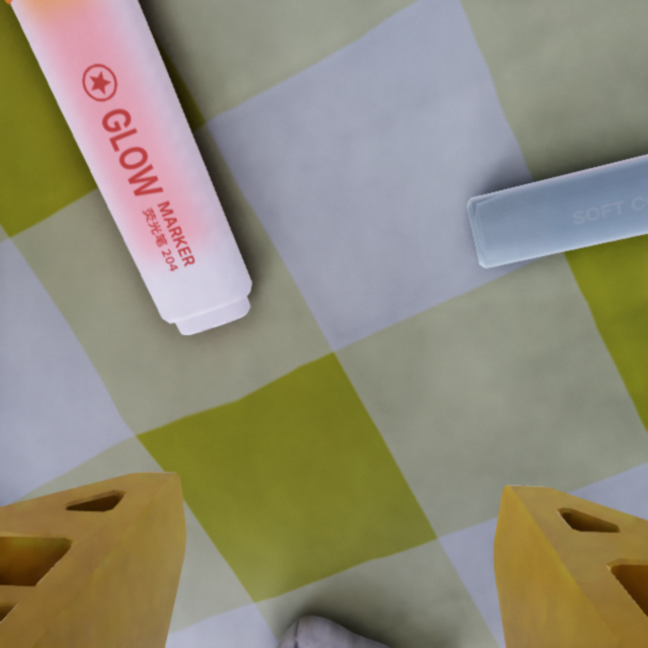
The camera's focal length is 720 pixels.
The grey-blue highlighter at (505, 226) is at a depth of 14 cm.
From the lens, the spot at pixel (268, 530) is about 19 cm away.
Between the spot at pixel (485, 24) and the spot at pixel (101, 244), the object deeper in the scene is the spot at pixel (101, 244).
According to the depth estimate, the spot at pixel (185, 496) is 19 cm from the camera.
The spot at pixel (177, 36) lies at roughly 15 cm from the camera.
